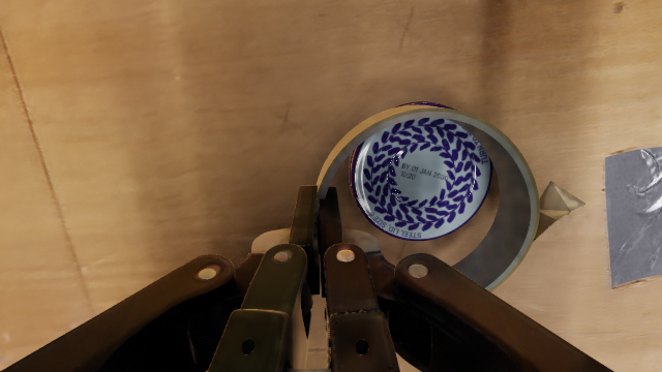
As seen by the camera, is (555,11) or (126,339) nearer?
(126,339)

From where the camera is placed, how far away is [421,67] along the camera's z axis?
0.15 metres

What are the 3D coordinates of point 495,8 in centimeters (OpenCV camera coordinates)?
(7.1, -7.7, 14.2)

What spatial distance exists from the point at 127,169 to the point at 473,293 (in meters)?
0.16

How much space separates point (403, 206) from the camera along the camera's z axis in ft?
0.52

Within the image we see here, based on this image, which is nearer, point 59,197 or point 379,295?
point 379,295

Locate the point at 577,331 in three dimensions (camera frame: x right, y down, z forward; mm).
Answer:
(135, 80, 181)

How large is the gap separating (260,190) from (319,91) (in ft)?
0.18

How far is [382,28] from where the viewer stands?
14.5 centimetres

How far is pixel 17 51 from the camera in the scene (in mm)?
149

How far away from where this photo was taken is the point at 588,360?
0.204ft

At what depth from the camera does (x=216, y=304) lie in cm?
8.0

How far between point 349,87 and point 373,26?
0.03 meters

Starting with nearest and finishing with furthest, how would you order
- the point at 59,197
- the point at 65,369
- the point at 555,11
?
the point at 65,369 < the point at 555,11 < the point at 59,197

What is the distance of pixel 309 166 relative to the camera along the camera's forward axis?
0.16 metres

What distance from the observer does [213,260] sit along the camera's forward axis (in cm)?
8.7

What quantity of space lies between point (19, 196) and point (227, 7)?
141mm
